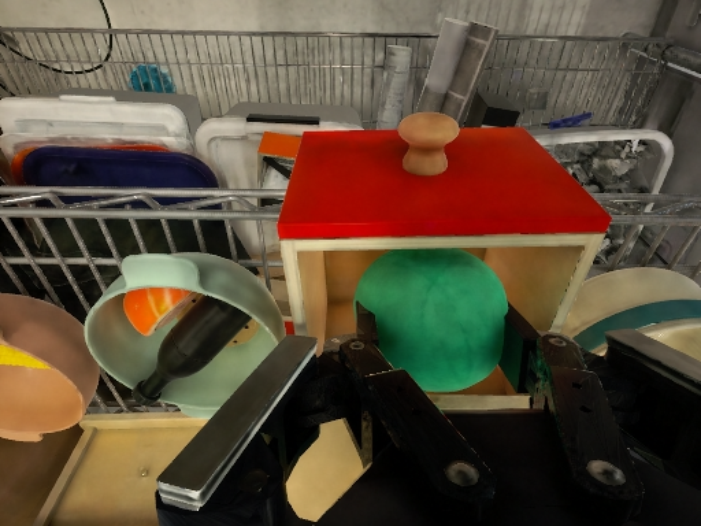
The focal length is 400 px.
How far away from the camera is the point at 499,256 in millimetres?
223

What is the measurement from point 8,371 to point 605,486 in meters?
0.411

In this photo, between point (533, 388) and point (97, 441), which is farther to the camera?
point (97, 441)

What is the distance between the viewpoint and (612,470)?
2.74 inches

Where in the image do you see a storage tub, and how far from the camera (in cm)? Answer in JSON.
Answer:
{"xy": [249, 107], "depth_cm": 72.6}

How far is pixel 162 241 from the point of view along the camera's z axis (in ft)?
2.252

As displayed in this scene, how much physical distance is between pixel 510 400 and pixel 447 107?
2.153 ft

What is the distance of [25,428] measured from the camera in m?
0.305

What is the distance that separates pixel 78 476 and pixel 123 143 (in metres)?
0.479

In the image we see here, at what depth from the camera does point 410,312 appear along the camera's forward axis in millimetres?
143

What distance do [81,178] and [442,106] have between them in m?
0.626

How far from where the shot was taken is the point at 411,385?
97mm

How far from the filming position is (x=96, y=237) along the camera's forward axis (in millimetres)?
673

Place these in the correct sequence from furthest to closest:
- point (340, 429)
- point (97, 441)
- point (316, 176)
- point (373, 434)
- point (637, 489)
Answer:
point (97, 441), point (340, 429), point (316, 176), point (373, 434), point (637, 489)

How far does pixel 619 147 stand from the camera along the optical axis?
0.701 metres

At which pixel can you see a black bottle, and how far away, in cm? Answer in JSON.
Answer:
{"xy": [215, 321], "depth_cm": 23.4}

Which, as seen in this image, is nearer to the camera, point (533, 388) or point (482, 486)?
point (482, 486)

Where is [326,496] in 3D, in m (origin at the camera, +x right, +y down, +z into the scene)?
(-0.015, 0.145, 0.246)

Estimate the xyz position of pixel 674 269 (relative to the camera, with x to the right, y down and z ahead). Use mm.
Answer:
(226, 4, 277)
